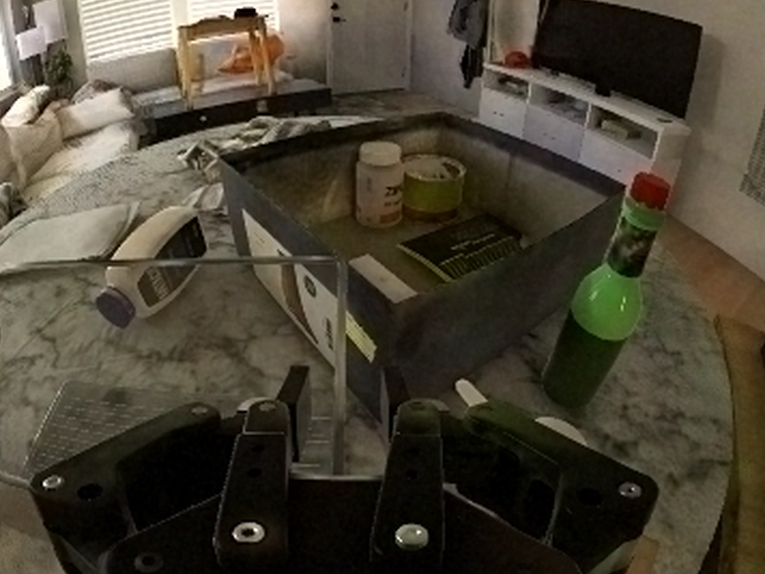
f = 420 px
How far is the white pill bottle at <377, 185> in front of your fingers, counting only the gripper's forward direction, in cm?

31.4

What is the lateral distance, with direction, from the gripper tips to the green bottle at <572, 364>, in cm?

right by 15.5

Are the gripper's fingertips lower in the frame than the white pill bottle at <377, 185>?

yes

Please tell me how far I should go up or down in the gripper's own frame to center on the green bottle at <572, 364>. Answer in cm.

down by 2.9

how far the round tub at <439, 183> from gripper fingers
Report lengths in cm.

35.7

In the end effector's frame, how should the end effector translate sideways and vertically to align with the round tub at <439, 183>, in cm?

right by 9.9; up by 11.0

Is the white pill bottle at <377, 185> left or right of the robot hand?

right

